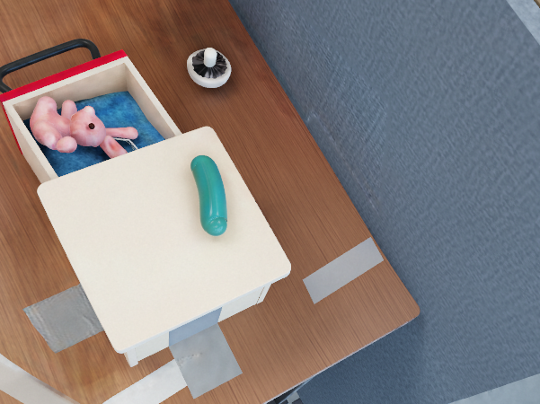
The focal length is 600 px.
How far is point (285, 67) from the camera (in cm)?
66.3
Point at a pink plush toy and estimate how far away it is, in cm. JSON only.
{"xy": [54, 128], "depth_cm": 49.9}
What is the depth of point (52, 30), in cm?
63.5
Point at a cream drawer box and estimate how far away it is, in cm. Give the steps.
Position in the image: (144, 255)
Edges: (78, 279), (250, 192)
Size in the image = √((250 − 78)² + (279 − 192)²) = 193 px
Real size ≈ 15.2 cm
Distance from the camera = focal length × real size ÷ size in the image = 600 × 15.2 ÷ 193 = 47.3 cm
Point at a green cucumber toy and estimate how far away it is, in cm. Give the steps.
Position in the image: (207, 191)
Edges: (198, 197), (225, 192)
Size in the image = √((225 − 198)² + (197 − 192)²) = 27 px
Real size ≈ 2.1 cm
Distance from the camera = focal length × real size ÷ size in the image = 600 × 2.1 ÷ 27 = 46.7 cm
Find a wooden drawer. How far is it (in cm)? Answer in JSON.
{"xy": [80, 85], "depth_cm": 53.2}
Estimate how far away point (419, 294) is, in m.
0.617
